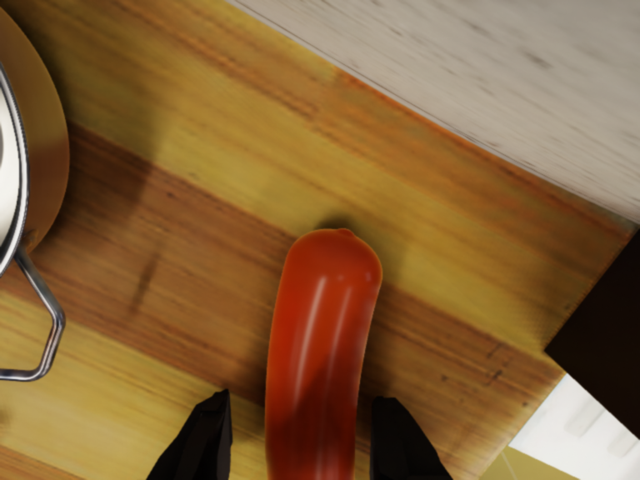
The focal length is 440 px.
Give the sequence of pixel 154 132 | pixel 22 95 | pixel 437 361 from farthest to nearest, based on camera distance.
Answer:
1. pixel 437 361
2. pixel 154 132
3. pixel 22 95

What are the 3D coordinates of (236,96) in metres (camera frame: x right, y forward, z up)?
(-0.023, 0.120, 0.040)

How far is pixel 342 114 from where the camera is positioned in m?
0.12

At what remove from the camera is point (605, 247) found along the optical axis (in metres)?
0.13

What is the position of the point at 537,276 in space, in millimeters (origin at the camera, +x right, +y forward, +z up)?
(67, 134, -11)

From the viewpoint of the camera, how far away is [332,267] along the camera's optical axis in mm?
107

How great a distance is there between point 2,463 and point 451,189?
182mm

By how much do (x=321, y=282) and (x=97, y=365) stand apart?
89 mm

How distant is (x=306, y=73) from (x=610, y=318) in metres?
0.11

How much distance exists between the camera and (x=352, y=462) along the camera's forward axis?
0.13m

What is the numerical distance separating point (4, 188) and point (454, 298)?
5.42 inches

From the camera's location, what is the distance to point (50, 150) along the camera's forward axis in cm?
10.9

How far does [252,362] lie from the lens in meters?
0.14

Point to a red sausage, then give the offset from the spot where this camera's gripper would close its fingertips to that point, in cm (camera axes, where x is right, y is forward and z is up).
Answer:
(313, 377), offset (0.5, -3.3, 2.6)

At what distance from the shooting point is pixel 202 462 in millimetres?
116

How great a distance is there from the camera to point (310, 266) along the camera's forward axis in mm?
108

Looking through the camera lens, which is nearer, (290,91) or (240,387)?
(290,91)

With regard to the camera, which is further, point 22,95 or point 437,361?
point 437,361
